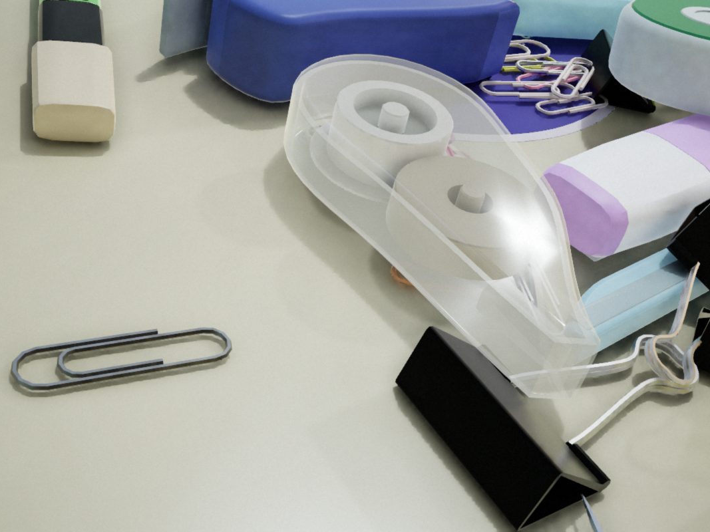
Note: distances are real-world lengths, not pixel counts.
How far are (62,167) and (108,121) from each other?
0.044ft

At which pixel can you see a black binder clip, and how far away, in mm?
(529, 474), 145 mm

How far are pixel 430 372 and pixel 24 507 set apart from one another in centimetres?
6.5

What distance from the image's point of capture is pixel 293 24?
0.704ft

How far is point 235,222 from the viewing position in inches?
7.54

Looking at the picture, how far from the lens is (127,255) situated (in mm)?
177

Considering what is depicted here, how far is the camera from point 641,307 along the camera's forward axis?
18.4cm

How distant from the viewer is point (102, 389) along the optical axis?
15.2 cm

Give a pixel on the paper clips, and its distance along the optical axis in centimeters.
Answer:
[554,68], 27.1 centimeters

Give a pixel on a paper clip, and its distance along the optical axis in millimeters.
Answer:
(120, 371), 153 millimeters

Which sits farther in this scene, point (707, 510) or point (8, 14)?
point (8, 14)

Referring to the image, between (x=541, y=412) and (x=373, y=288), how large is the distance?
39 mm

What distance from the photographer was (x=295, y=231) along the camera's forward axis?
193 mm

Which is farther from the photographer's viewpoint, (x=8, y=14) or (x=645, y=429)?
(x=8, y=14)

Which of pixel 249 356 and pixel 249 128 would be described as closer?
pixel 249 356

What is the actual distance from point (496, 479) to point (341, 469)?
0.077 ft

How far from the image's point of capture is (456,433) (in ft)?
0.508

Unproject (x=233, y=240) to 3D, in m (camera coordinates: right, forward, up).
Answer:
(-0.023, 0.187, 0.005)

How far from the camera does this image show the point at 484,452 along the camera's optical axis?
0.495 feet

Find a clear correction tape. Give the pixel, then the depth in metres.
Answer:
[434,137], 0.194 metres

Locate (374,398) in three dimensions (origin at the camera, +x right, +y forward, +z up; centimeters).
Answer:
(0.3, 16.3, -2.2)
